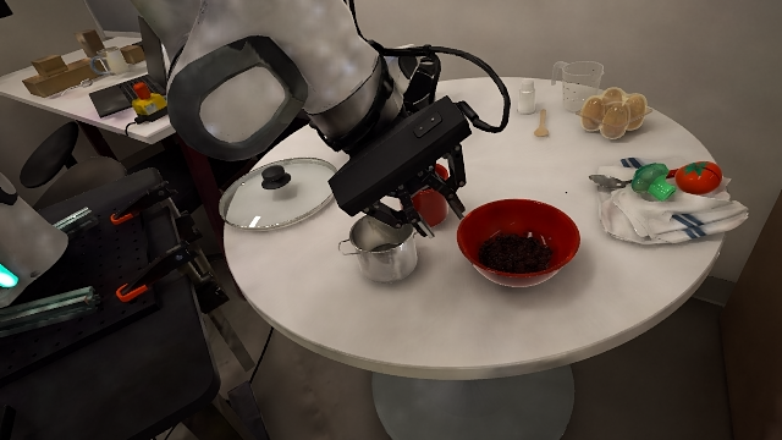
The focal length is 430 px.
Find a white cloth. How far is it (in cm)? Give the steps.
Pixel: (694, 213)
Edge pixels: (600, 218), (739, 202)
Apparent size = √((739 - 600)² + (218 - 202)²) = 140 px
Real size ≈ 19.9 cm
Distance = focal length × real size / apparent size = 430 × 19.9 / 140 = 61.1 cm
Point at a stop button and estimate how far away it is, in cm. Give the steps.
Pixel: (158, 106)
Edge pixels: (146, 84), (152, 122)
Apparent size = √((152 - 146)² + (122 - 84)²) = 38 px
Real size ≈ 11.3 cm
Distance = focal length × real size / apparent size = 430 × 11.3 / 38 = 127.9 cm
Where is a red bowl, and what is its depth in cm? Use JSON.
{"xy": [494, 214], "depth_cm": 65.1}
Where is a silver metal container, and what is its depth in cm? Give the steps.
Pixel: (394, 259)
Edge pixels: (339, 242), (416, 257)
Apparent size = √((416 - 339)² + (257 - 242)²) = 78 px
Real size ≈ 11.6 cm
Distance = focal length × real size / apparent size = 430 × 11.6 / 78 = 63.9 cm
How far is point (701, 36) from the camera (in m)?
1.003
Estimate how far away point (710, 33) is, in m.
0.991
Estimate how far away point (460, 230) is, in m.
0.609
